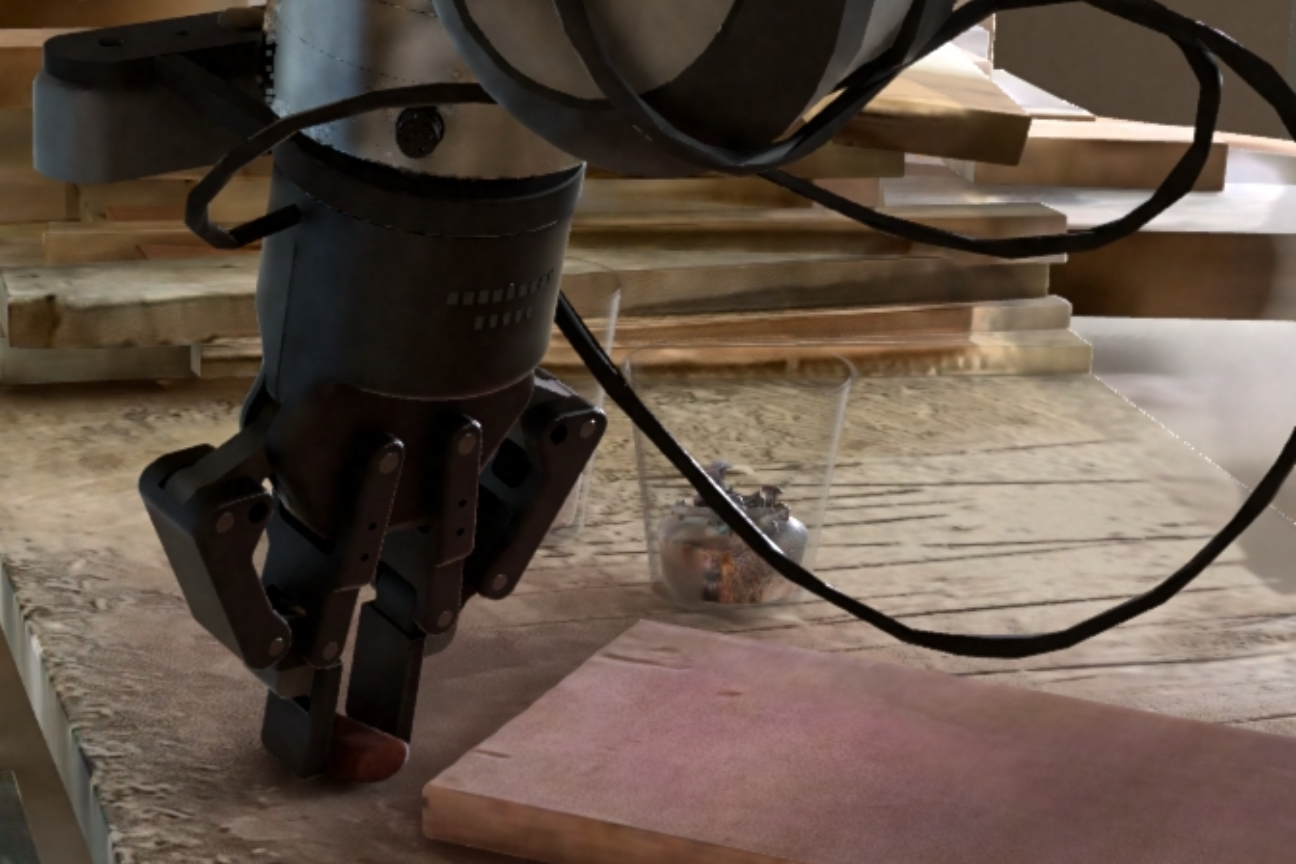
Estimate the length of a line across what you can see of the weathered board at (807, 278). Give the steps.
True span ≈ 2.2 cm
Opposite edges: (807, 253), (807, 311)
Span in pixels = 311 - 253 = 58 px
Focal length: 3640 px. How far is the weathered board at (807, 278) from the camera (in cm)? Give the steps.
Depth = focal length * true span / span in pixels = 3640 * 2.2 / 58 = 138.1 cm
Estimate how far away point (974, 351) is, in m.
1.333
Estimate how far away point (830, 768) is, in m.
0.946
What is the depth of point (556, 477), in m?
0.966
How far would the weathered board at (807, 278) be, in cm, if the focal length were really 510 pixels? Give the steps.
Depth = focal length * true span / span in pixels = 510 * 2.2 / 58 = 19.3 cm
